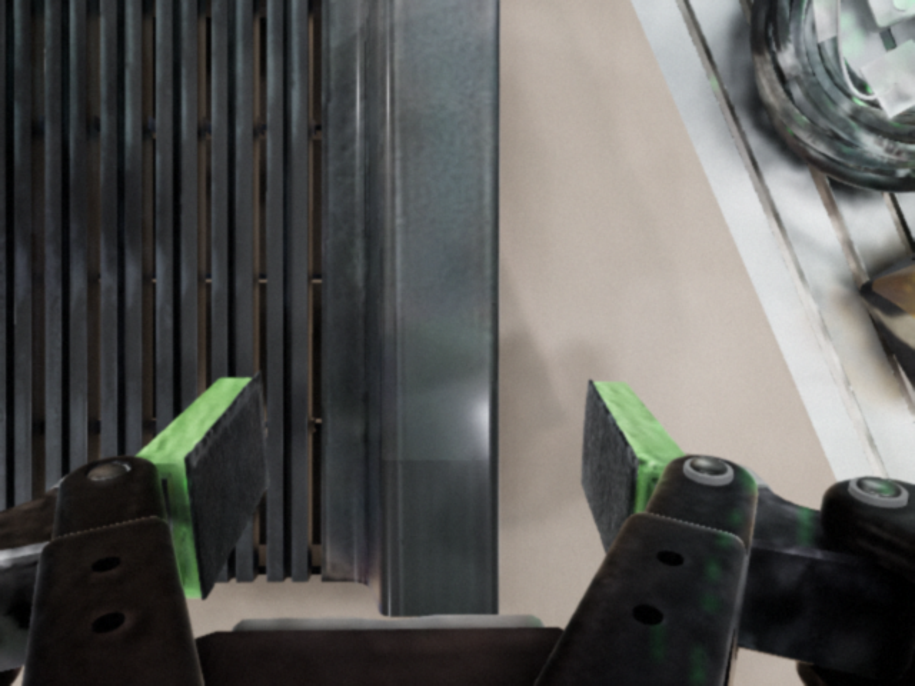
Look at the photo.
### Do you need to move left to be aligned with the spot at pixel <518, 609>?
no

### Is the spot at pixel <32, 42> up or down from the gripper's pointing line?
up

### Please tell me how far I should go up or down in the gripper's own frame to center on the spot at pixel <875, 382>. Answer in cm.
down by 5.9

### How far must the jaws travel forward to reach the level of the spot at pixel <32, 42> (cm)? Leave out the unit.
7.7

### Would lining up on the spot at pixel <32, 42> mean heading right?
no

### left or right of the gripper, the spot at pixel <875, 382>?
right

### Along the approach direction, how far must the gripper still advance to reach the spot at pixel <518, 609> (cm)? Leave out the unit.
5.9

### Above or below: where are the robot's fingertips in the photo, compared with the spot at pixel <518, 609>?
above

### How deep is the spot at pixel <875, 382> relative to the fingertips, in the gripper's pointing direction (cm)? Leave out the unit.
20.2

